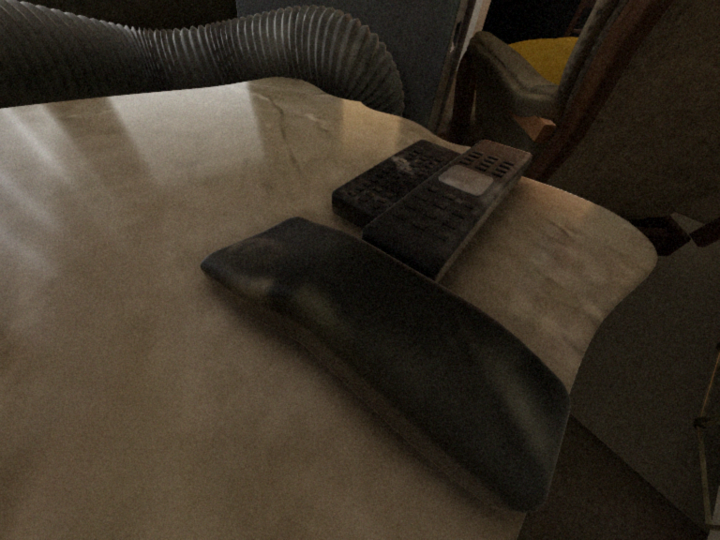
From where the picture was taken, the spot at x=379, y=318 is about 3 in away.
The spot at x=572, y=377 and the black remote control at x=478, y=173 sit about 5 in from each other.
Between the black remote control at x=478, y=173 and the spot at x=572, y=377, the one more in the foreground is the spot at x=572, y=377.
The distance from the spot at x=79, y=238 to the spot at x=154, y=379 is 5 in.
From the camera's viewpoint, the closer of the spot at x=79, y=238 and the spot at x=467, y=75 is the spot at x=79, y=238.
